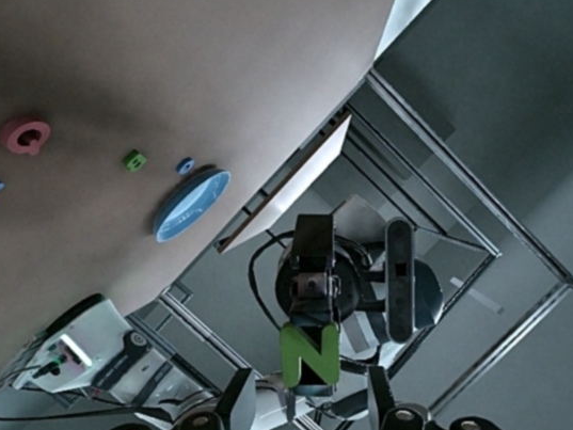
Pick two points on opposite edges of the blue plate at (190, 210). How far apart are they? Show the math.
True size ~ 17.9 cm
Edges: (155, 236), (223, 169)
Size in the image = sqrt((223 - 155)**2 + (236 - 169)**2) = 95 px
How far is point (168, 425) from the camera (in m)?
0.76
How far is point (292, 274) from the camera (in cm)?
30.4
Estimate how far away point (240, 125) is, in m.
0.67
